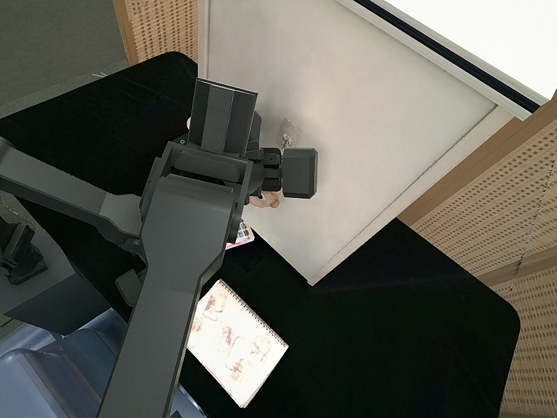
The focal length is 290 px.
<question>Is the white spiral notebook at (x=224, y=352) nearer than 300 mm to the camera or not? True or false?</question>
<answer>False.</answer>
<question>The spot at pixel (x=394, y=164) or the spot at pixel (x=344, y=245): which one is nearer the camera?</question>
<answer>The spot at pixel (x=394, y=164).</answer>
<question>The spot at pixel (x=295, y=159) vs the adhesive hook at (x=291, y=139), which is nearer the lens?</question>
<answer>The spot at pixel (x=295, y=159).</answer>
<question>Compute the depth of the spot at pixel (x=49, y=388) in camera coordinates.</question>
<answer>501 mm.</answer>
